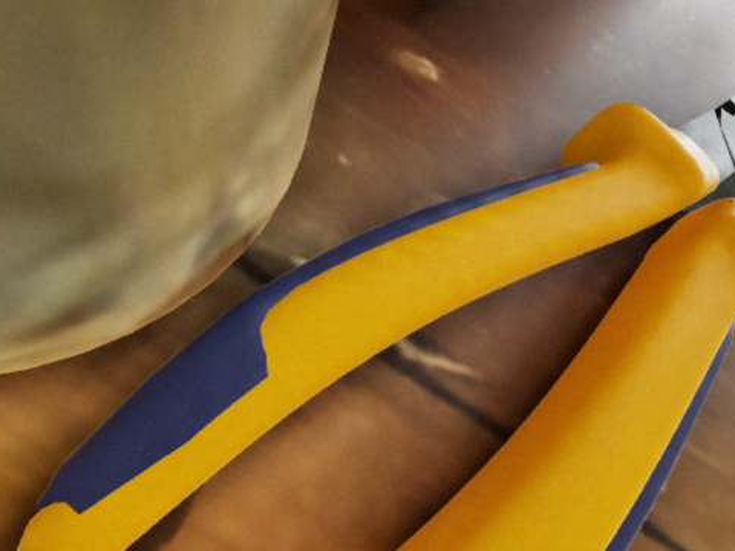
Of the spot at pixel (x=189, y=106) and the yellow handled pliers at (x=337, y=317), which is a longer way from the camera?
Answer:
The yellow handled pliers at (x=337, y=317).
Which is closer to the camera if you compare the spot at pixel (x=450, y=204) and the spot at pixel (x=118, y=317)?
Answer:
The spot at pixel (x=118, y=317).
What's the z-distance of the spot at pixel (x=604, y=361) from the camera?
Answer:
0.076m.
How far is the spot at pixel (x=476, y=487) from me, looking through this camera?
Answer:
0.069m.
Work out how far the yellow handled pliers at (x=337, y=317) is from the spot at pixel (x=118, y=317).
Answer:
0.029m.
How far is the spot at pixel (x=604, y=361) away from the spot at pixel (x=450, y=204)?
Answer:
0.038m.
For the log: distance between the spot at pixel (x=189, y=106) and the spot at pixel (x=476, y=487)?
Answer:
0.067m.
